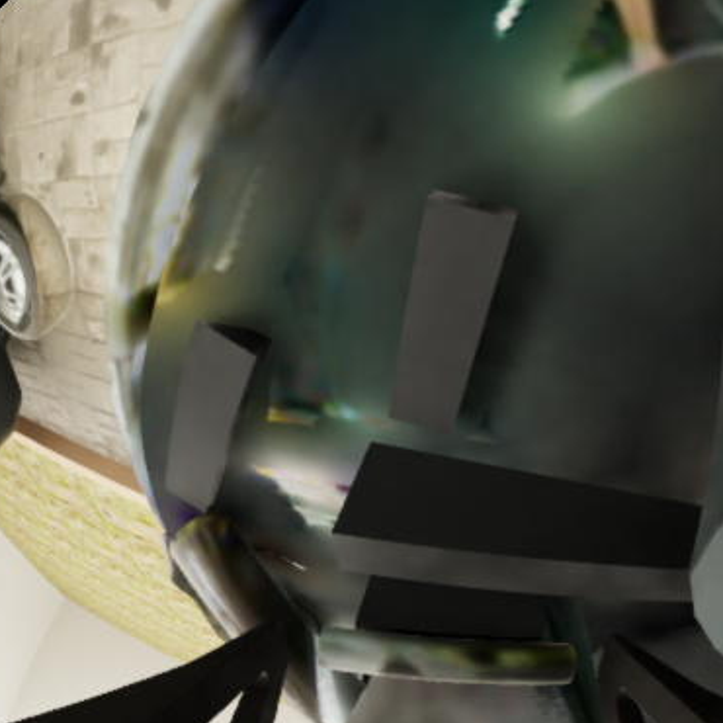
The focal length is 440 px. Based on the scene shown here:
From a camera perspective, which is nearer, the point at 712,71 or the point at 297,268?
the point at 712,71

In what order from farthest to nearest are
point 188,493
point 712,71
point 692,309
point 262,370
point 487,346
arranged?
point 188,493
point 262,370
point 487,346
point 692,309
point 712,71

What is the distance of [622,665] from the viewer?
0.068 metres

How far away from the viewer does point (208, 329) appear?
98 millimetres

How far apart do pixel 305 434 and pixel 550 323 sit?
72mm

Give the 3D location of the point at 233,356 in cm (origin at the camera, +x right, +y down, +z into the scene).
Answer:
(-3.0, -0.2, 10.0)

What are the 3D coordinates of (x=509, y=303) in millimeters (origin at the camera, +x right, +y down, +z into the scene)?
(28, -12, 81)

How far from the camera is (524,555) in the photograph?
3.20 inches

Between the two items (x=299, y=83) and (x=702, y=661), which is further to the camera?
(x=702, y=661)

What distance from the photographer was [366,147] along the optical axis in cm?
7.2

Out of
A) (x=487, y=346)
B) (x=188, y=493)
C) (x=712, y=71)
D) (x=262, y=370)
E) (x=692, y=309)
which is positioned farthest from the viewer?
(x=188, y=493)

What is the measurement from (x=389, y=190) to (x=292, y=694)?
0.150 meters

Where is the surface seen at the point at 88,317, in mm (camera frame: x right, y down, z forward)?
(-1020, -218, 1446)

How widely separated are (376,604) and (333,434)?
47 millimetres

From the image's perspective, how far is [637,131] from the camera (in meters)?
0.055

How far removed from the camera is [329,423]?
4.54 inches

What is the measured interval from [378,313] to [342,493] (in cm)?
6.4

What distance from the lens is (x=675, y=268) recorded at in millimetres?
64

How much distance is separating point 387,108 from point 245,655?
0.107 metres

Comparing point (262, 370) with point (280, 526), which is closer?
point (262, 370)

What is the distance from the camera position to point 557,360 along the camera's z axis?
8.3 cm

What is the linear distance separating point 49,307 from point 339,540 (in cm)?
163.5

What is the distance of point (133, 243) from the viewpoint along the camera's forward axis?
8.9 centimetres
